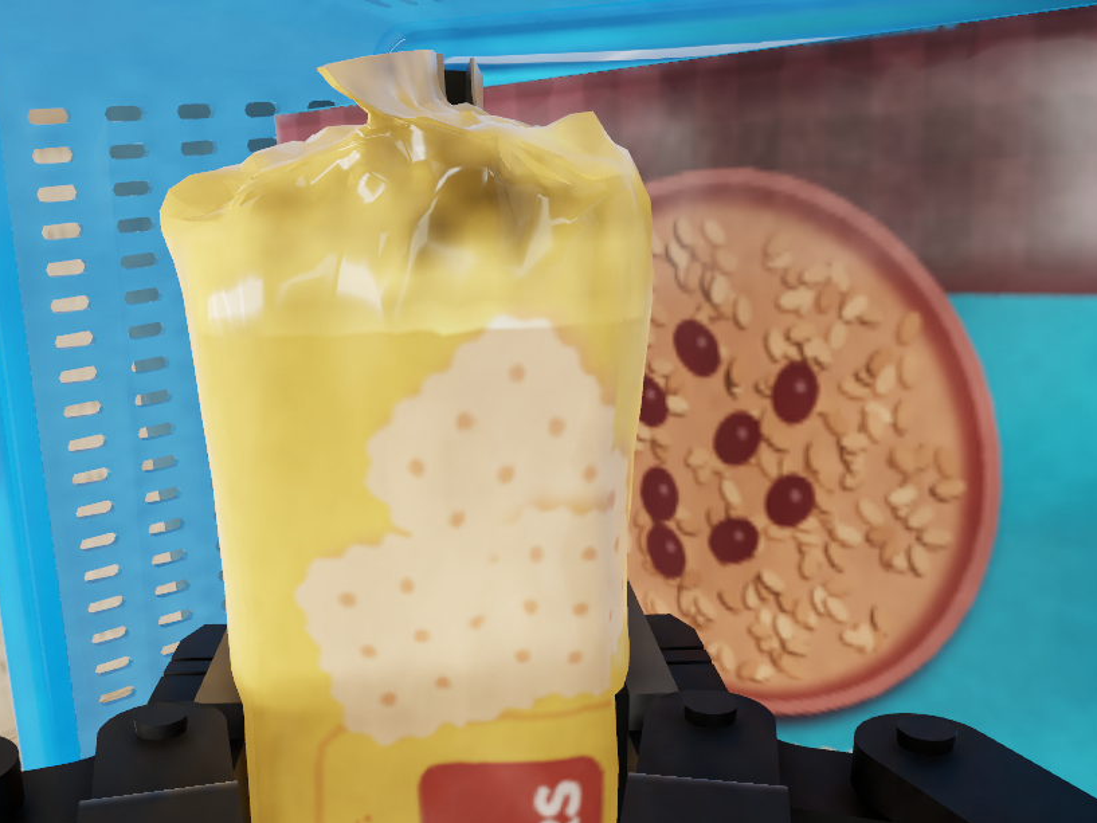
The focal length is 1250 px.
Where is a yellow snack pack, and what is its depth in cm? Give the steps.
Pixel: (471, 516)
Edge pixels: (216, 514), (633, 463)
Span in pixels = √((633 − 216)² + (514 − 463)²) = 420 px
Real span ≈ 4.0 cm
Distance from the camera = focal length × real span ÷ span in pixels = 1250 × 4.0 ÷ 420 = 11.9 cm
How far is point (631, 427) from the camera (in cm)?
12.0
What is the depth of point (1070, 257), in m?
0.162
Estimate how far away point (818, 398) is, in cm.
19.0
